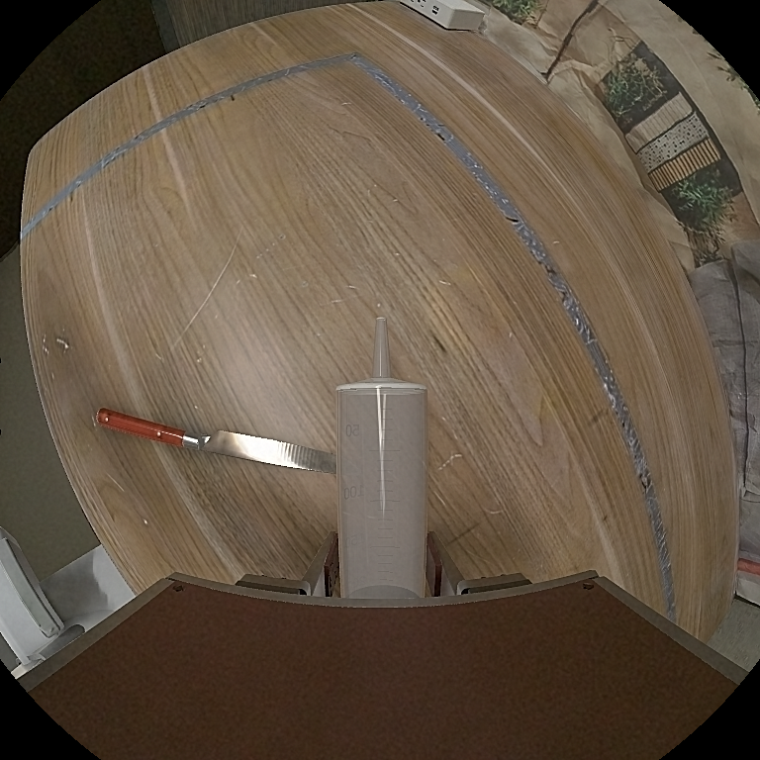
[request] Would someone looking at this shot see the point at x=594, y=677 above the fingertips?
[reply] no
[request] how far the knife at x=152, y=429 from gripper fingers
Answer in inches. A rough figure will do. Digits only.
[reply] 7
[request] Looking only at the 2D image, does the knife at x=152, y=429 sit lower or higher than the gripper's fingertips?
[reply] higher
